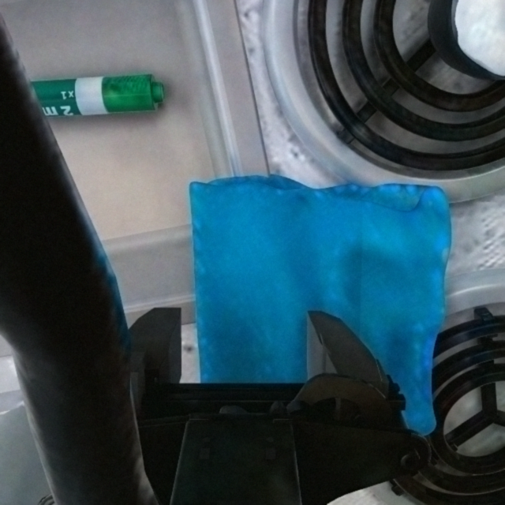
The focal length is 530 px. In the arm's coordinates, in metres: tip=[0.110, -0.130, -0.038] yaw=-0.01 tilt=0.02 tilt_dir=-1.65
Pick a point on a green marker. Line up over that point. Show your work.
Green marker: pixel (66, 99)
Where the gripper would land: (245, 321)
Gap right in the picture ≈ -0.085 m
Gap up in the picture ≈ 0.087 m
Picture right, in the arm's axes = (cos(yaw), sin(yaw)) = (cos(-0.01), sin(-0.01)) = (1.000, -0.010)
Picture up, in the arm's axes = (-sin(yaw), cos(yaw)) = (0.010, 1.000)
Move = gap right × picture right + gap up × picture up = -0.085 × (1.000, -0.010) + 0.087 × (0.010, 1.000) = (-0.084, 0.088) m
Goal = tip + move = (0.110, -0.130) + (-0.084, 0.088) = (0.026, -0.042) m
Length of the move = √((-0.084)² + 0.088²) = 0.122 m
Lined up before the move (within 0.02 m)? 0.122 ≥ 0.02, so no
